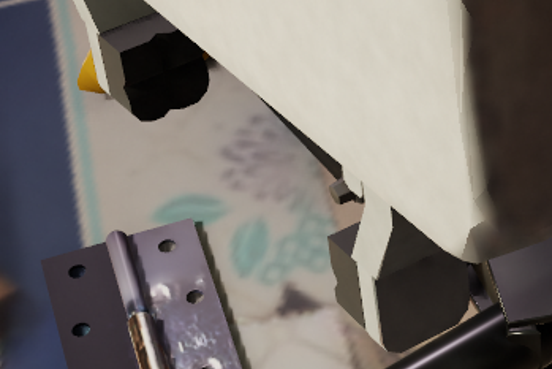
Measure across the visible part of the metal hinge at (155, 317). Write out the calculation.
Real size ≈ 4.3 cm
Opposite edges: (62, 348), (217, 298)
Size in the image = √((217 − 62)² + (348 − 298)²) = 163 px
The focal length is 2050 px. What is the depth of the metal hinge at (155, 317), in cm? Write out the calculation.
Distance from the camera = focal length × real size ÷ size in the image = 2050 × 4.3 ÷ 163 = 54.1 cm
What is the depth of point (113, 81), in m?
0.40
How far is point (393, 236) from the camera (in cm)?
31.3
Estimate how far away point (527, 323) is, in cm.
49.5
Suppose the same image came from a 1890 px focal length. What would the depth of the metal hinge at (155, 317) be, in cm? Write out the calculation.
Distance from the camera = focal length × real size ÷ size in the image = 1890 × 4.3 ÷ 163 = 49.9 cm
